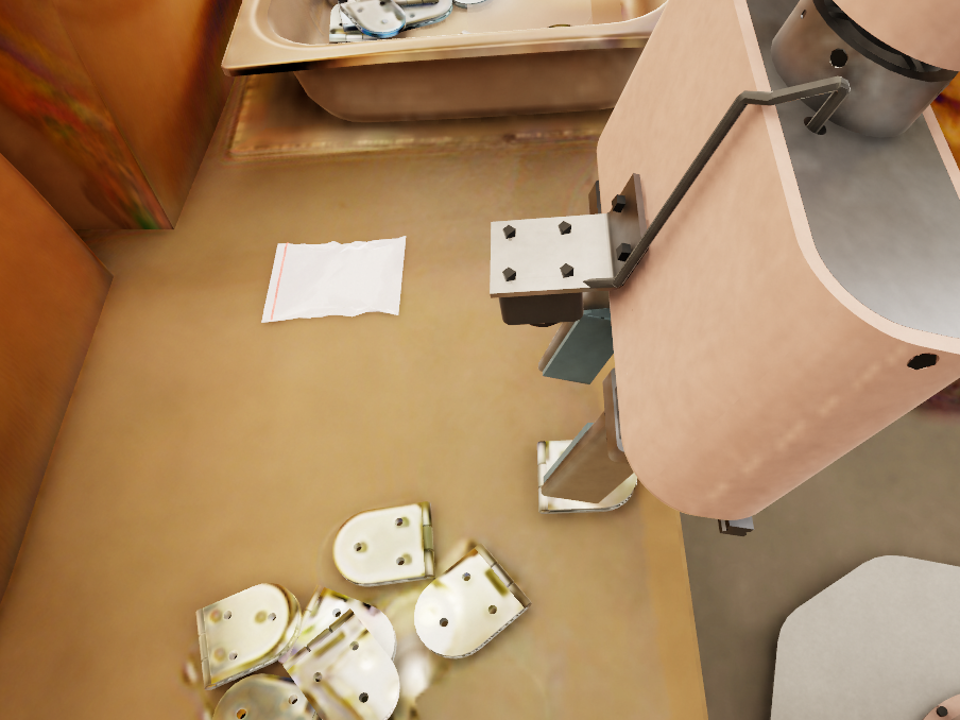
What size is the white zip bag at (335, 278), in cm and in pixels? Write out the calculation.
Actual span ≈ 7.2 cm
Opposite edges: (269, 282), (402, 275)
Span in the image = √((402 − 269)² + (282 − 275)²) = 133 px
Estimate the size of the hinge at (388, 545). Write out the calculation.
Actual span ≈ 4.3 cm
Opposite edges: (332, 553), (433, 539)
Span in the image = √((433 − 332)² + (553 − 539)²) = 102 px
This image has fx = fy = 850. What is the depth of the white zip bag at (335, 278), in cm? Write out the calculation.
Distance = focal length × actual span ÷ span in the image = 850 × 7.2 ÷ 133 = 46.0 cm
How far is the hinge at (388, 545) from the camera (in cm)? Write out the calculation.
Distance = focal length × actual span ÷ span in the image = 850 × 4.3 ÷ 102 = 35.8 cm
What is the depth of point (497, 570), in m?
0.348
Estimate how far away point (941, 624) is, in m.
0.961
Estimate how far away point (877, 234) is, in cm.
16.4
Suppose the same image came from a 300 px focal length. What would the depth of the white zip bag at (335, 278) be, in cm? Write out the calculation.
Distance = focal length × actual span ÷ span in the image = 300 × 7.2 ÷ 133 = 16.2 cm
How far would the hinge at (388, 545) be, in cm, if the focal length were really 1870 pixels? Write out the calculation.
Distance = focal length × actual span ÷ span in the image = 1870 × 4.3 ÷ 102 = 78.8 cm
